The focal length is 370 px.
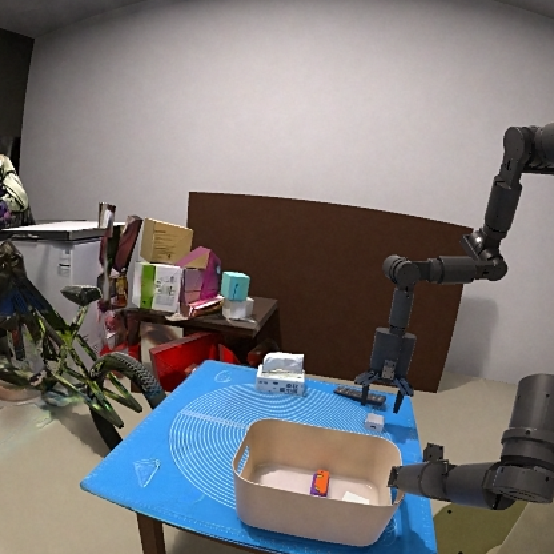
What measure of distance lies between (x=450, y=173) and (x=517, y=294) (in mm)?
917

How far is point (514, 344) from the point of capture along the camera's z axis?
7.313 feet

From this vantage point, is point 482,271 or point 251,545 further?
point 482,271

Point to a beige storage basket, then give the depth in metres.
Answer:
(275, 452), 0.690 metres

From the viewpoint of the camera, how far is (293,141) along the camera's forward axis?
2413mm

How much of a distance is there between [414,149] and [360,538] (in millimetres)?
2271

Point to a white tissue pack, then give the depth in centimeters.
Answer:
(269,381), 101.0 centimeters

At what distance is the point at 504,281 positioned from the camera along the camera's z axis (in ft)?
7.21

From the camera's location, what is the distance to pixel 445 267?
0.82m

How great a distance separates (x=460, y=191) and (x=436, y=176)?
18.1 cm

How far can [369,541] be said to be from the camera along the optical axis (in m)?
0.49

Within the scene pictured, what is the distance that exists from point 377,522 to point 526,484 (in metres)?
0.35

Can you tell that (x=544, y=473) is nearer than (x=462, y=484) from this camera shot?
Yes

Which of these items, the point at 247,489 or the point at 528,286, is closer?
the point at 247,489

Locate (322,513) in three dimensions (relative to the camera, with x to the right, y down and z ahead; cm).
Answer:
(7.5, 35.5, 48.3)

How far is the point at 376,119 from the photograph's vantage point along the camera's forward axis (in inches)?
88.76

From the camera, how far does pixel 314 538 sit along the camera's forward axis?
50.1 cm

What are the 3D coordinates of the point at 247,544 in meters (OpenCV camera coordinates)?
(-0.044, 0.428, 0.492)

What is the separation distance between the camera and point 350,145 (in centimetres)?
232.6
